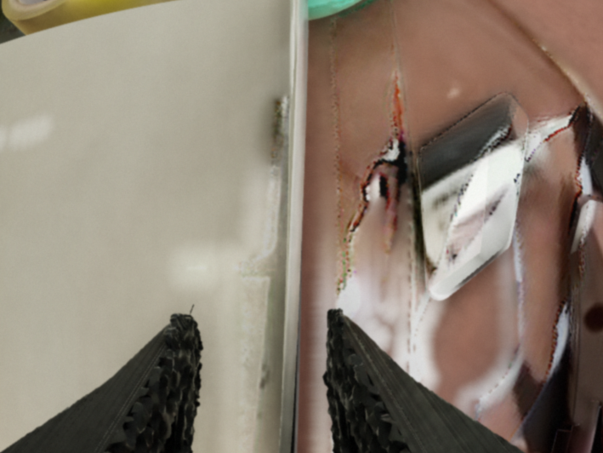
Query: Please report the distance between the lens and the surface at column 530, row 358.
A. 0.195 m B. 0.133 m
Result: B
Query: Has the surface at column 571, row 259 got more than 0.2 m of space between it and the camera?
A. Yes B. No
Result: B
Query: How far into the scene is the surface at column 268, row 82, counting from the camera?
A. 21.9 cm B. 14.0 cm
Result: B
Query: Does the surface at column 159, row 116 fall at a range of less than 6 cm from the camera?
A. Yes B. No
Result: B
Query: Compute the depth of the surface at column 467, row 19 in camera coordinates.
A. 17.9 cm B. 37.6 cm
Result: A
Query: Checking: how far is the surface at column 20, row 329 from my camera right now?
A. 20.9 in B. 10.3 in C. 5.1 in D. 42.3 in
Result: C
